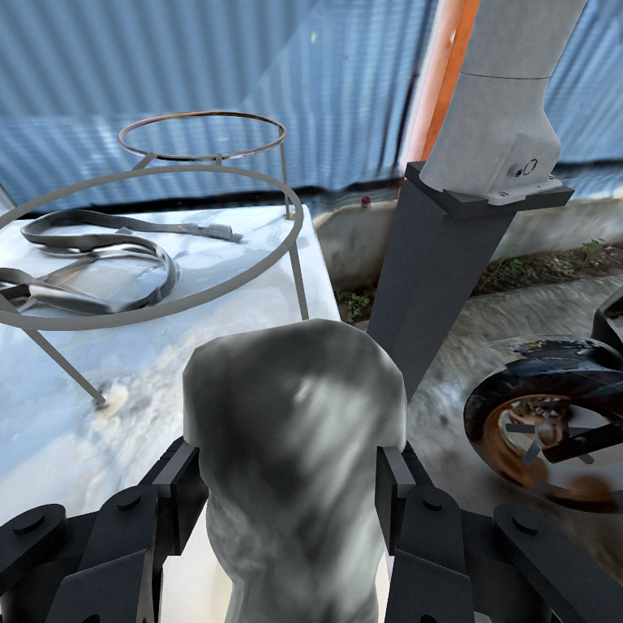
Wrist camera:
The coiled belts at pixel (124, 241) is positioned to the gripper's left.
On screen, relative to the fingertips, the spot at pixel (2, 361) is higher.
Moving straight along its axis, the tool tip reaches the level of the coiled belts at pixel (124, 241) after 226 millimetres.
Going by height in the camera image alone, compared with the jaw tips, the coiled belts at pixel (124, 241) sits higher.
